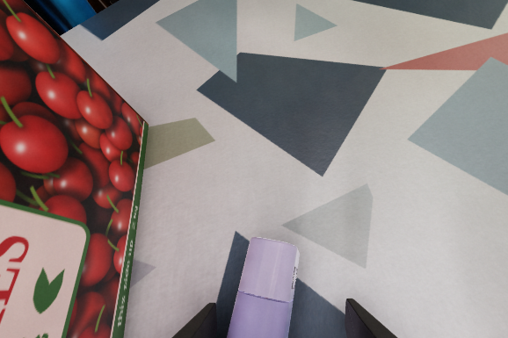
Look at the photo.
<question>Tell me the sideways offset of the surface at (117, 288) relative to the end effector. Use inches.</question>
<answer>left: 3.2</answer>
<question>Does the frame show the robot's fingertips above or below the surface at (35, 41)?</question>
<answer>below</answer>
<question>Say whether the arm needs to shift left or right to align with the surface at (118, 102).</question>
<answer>left</answer>
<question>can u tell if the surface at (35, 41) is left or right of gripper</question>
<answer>left</answer>
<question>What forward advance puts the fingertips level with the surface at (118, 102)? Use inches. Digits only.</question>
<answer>2.7</answer>
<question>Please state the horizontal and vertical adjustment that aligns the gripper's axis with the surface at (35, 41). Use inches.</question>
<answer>left: 4.4 and up: 4.6</answer>
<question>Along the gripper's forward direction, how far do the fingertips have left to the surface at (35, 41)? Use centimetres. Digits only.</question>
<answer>2.6</answer>
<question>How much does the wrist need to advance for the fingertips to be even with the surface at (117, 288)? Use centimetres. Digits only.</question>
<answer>1.7</answer>
